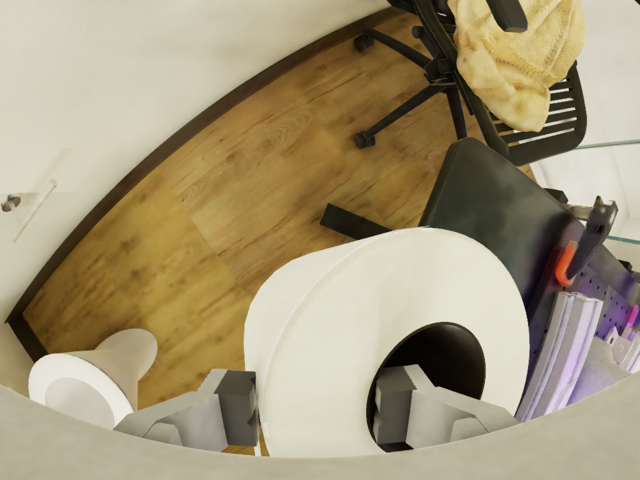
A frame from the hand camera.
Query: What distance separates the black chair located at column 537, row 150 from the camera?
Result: About 52 centimeters.
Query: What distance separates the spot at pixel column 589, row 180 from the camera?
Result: About 109 centimeters.
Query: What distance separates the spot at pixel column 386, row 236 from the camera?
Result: About 8 centimeters.
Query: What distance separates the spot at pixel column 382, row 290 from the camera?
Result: About 8 centimeters.
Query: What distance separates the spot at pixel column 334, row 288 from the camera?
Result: About 8 centimeters.
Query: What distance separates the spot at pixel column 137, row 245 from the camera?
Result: About 92 centimeters.
